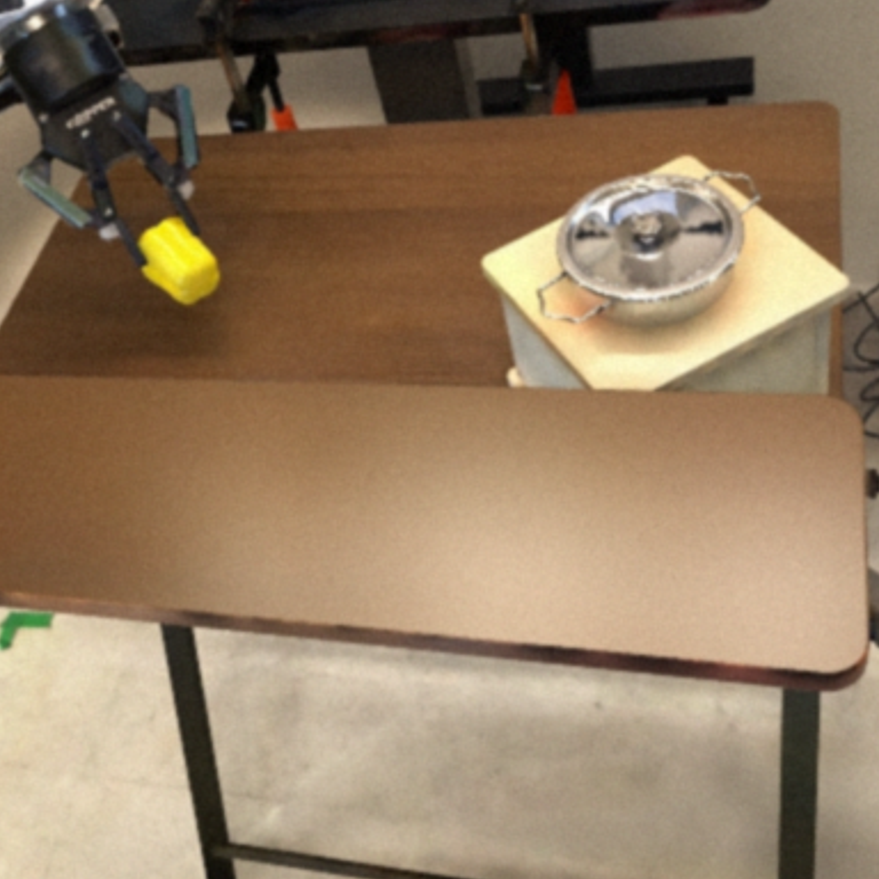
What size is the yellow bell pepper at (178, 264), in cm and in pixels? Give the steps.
Physical size ≈ 6.1 cm
Endpoints: (149, 230), (205, 294)
Size in pixels = √((205 − 149)² + (294 − 230)²) = 85 px
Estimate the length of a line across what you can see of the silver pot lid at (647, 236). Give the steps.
Physical size ≈ 9.8 cm
Endpoints: (556, 236), (741, 236)
Size in pixels = 741 − 556 = 185 px
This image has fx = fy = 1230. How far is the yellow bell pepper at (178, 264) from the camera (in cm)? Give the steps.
Depth = focal length × physical size ÷ size in pixels = 1230 × 6.1 ÷ 85 = 88.3 cm
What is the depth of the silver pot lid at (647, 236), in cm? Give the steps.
Depth = focal length × physical size ÷ size in pixels = 1230 × 9.8 ÷ 185 = 65.2 cm
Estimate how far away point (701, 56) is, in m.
2.168
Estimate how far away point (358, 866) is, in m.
1.295
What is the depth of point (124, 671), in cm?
161.3
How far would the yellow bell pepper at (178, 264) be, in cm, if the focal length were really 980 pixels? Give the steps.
Depth = focal length × physical size ÷ size in pixels = 980 × 6.1 ÷ 85 = 70.3 cm
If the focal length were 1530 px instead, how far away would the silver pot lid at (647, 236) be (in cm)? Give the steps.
Depth = focal length × physical size ÷ size in pixels = 1530 × 9.8 ÷ 185 = 81.0 cm
